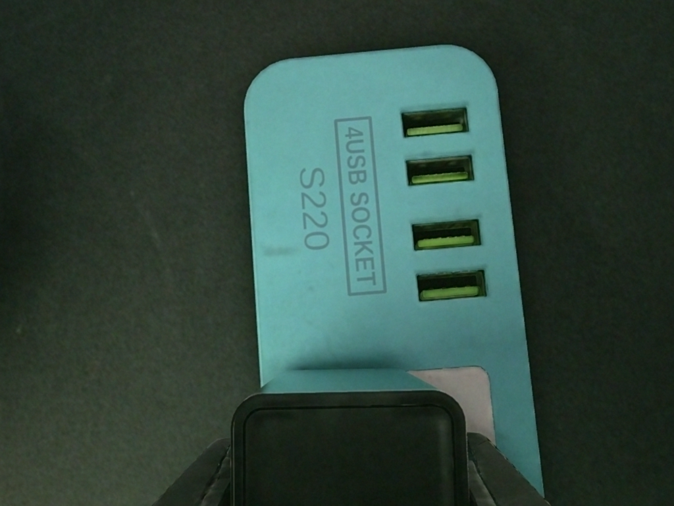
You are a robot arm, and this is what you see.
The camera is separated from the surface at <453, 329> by 12 centimeters.
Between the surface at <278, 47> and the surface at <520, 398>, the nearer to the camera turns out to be the surface at <520, 398>.
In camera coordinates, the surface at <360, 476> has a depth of 7 centimeters.
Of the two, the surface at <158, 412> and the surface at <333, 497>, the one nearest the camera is the surface at <333, 497>.
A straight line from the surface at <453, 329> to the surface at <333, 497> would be 6 centimeters long.
